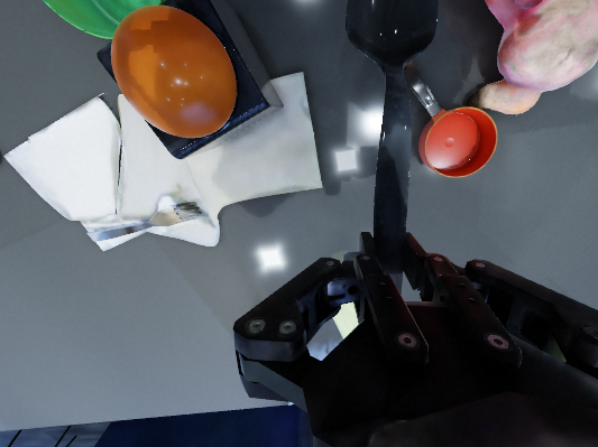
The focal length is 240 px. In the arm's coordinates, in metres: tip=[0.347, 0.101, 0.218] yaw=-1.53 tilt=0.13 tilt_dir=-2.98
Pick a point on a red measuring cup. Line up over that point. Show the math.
Red measuring cup: at (468, 149)
Where the gripper would land: (361, 176)
Offset right in the picture ≈ 0.124 m
Offset up in the picture ≈ 0.038 m
Picture right, in the arm's axes = (cos(yaw), sin(yaw)) = (cos(-1.53), sin(-1.53)) = (0.041, -0.999)
Picture up, in the arm's axes = (-sin(yaw), cos(yaw)) = (0.999, 0.041)
Move = offset right × picture right + offset up × picture up = 0.124 × (0.041, -0.999) + 0.038 × (0.999, 0.041) = (0.043, -0.122) m
Target = tip + move = (0.347, 0.101) + (0.043, -0.122) = (0.390, -0.021) m
Distance to move = √(0.043² + (-0.122)²) = 0.129 m
Lined up before moving (within 0.02 m)? 0.129 ≥ 0.02, so no
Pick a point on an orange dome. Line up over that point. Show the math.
Orange dome: at (200, 89)
Where the gripper would land: (361, 176)
Offset right in the picture ≈ -0.130 m
Offset up in the picture ≈ 0.094 m
Picture right, in the arm's axes = (cos(yaw), sin(yaw)) = (cos(-1.53), sin(-1.53)) = (0.041, -0.999)
Picture up, in the arm's axes = (-sin(yaw), cos(yaw)) = (0.999, 0.041)
Move = offset right × picture right + offset up × picture up = -0.130 × (0.041, -0.999) + 0.094 × (0.999, 0.041) = (0.089, 0.134) m
Target = tip + move = (0.347, 0.101) + (0.089, 0.134) = (0.436, 0.235) m
Distance to move = √(0.089² + 0.134²) = 0.161 m
Lined up before moving (within 0.02 m)? 0.161 ≥ 0.02, so no
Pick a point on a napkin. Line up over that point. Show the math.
Napkin: at (80, 141)
Where the gripper would land: (361, 176)
Offset right in the picture ≈ -0.338 m
Offset up in the picture ≈ 0.040 m
Picture right, in the arm's axes = (cos(yaw), sin(yaw)) = (cos(-1.53), sin(-1.53)) = (0.041, -0.999)
Picture up, in the arm's axes = (-sin(yaw), cos(yaw)) = (0.999, 0.041)
Move = offset right × picture right + offset up × picture up = -0.338 × (0.041, -0.999) + 0.040 × (0.999, 0.041) = (0.026, 0.339) m
Target = tip + move = (0.347, 0.101) + (0.026, 0.339) = (0.373, 0.440) m
Distance to move = √(0.026² + 0.339²) = 0.340 m
Lined up before moving (within 0.02 m)? 0.340 ≥ 0.02, so no
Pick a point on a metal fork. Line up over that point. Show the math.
Metal fork: at (164, 217)
Where the gripper would land: (361, 176)
Offset right in the picture ≈ -0.266 m
Offset up in the picture ≈ -0.058 m
Picture right, in the arm's axes = (cos(yaw), sin(yaw)) = (cos(-1.53), sin(-1.53)) = (0.041, -0.999)
Picture up, in the arm's axes = (-sin(yaw), cos(yaw)) = (0.999, 0.041)
Move = offset right × picture right + offset up × picture up = -0.266 × (0.041, -0.999) + (-0.058) × (0.999, 0.041) = (-0.069, 0.263) m
Target = tip + move = (0.347, 0.101) + (-0.069, 0.263) = (0.278, 0.364) m
Distance to move = √((-0.069)² + 0.263²) = 0.272 m
Lined up before moving (within 0.02 m)? 0.272 ≥ 0.02, so no
